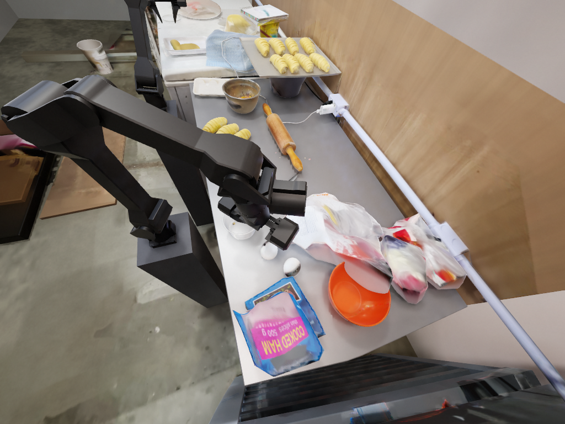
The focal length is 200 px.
The orange plastic bowl seen at (347, 295) is how far from the camera, in centimetres?
It's 55.6 cm away.
Is distance camera to the spiral notebook seen at (267, 15) smaller than 200 cm? True or false?
True.
From the viewpoint of this shot, is pixel (309, 221) under 30 cm away? True or false?
False.
How far is pixel (244, 135) from me, looking through this camera, in centimetres?
Estimated at 80.3 cm.
How far off is pixel (278, 323) from whoever took this picture, in centimetres?
Maybe 43.3 cm.
Calculate the distance from the orange plastic bowl seen at (347, 295) to the spiral notebook seen at (267, 15). (in centimetres)
137.7 cm
Taking depth into account, what's the distance between pixel (314, 173) and pixel (244, 135), in centimetres?
Estimated: 31.4 cm.
How far is pixel (294, 127) from where the picture was taken, in centimetres?
About 91.7 cm.
